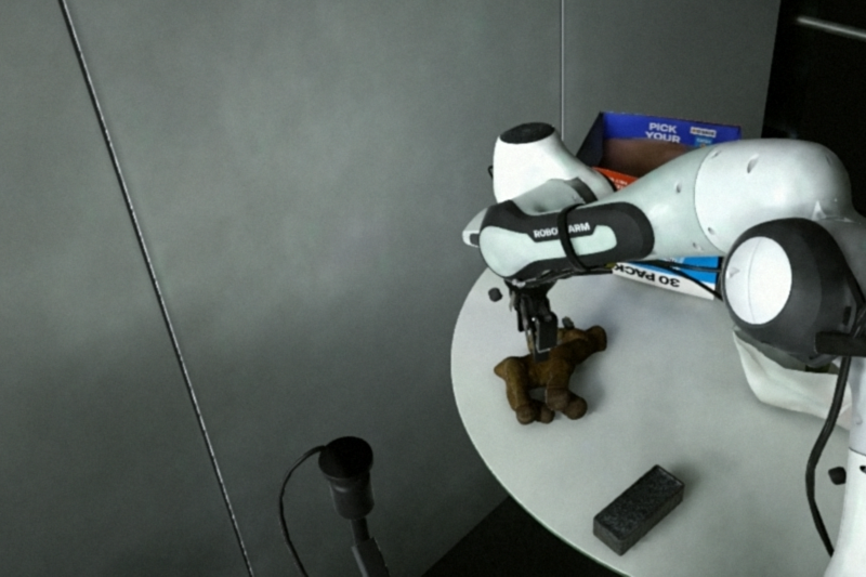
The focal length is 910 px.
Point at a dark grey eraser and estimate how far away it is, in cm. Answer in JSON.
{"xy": [622, 529], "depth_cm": 112.0}
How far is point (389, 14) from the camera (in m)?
1.542
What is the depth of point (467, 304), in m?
1.533
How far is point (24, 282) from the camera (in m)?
1.242
